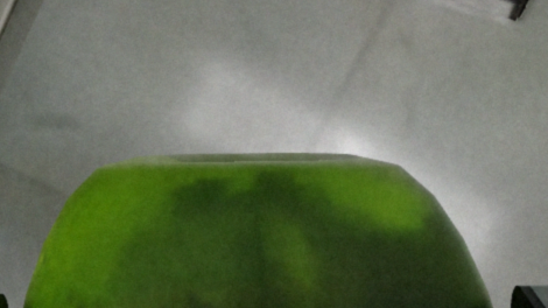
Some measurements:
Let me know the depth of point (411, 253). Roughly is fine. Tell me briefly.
Around 13cm.
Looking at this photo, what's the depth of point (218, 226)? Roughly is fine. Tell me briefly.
Estimated at 13cm.
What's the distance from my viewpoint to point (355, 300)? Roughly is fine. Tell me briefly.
Around 13cm.
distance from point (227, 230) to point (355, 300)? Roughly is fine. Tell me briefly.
They're about 2cm apart.
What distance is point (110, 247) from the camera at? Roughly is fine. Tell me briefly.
Looks like 13cm.
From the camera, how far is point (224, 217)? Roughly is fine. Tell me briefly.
About 13cm from the camera.
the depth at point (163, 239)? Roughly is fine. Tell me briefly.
It's about 13cm away.
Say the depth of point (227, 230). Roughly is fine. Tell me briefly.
Approximately 13cm.
